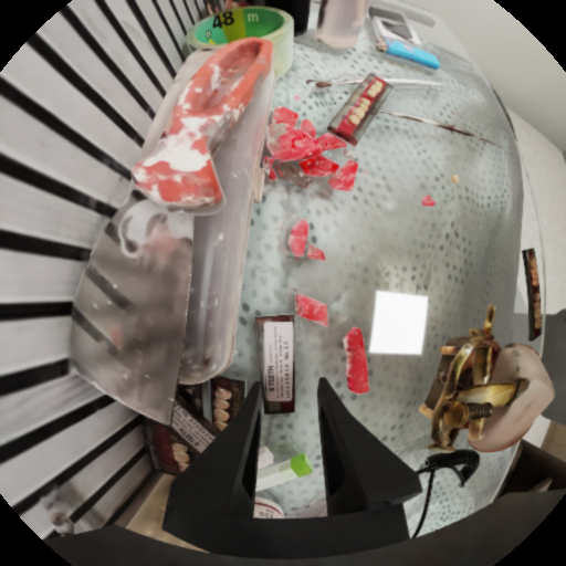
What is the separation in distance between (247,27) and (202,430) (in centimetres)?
33.6

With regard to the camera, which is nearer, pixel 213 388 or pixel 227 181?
pixel 227 181

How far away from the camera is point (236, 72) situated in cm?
9.4

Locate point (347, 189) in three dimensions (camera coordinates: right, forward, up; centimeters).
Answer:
(4.2, 14.7, 6.1)

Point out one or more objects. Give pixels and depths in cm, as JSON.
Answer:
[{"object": "red wax strip", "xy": [358, 355], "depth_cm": 13.9}, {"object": "dental model", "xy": [502, 401], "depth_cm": 7.1}]

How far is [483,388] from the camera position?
73 mm

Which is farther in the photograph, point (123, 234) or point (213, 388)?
point (213, 388)

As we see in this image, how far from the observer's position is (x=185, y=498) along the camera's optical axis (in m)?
0.05

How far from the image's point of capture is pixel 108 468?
8.6 cm

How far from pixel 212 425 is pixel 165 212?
123 millimetres

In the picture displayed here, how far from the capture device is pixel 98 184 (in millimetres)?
93

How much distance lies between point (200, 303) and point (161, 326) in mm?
18

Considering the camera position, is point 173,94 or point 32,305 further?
point 173,94

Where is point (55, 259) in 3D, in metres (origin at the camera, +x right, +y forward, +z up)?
(-0.098, 0.072, 0.010)

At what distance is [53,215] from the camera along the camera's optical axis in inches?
2.67

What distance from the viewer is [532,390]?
67 mm

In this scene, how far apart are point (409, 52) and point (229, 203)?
0.27 meters

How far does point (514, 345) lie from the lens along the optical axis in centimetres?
9.0
